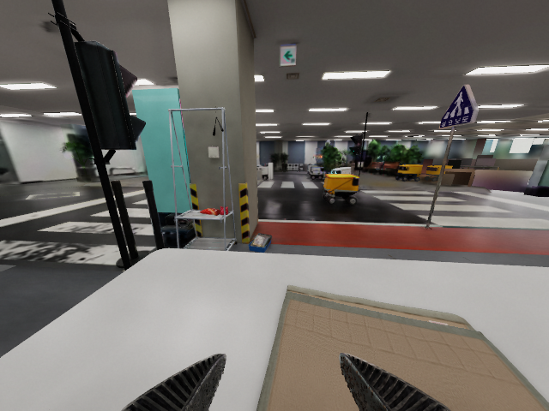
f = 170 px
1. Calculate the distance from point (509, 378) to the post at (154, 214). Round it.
roughly 2.13 metres
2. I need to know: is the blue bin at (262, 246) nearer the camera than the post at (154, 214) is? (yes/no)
No
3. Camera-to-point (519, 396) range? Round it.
Approximately 0.21 metres.
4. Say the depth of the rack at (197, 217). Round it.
Close to 1.87 metres.
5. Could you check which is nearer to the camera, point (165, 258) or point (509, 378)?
Point (509, 378) is nearer.
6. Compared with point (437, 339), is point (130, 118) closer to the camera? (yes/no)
No
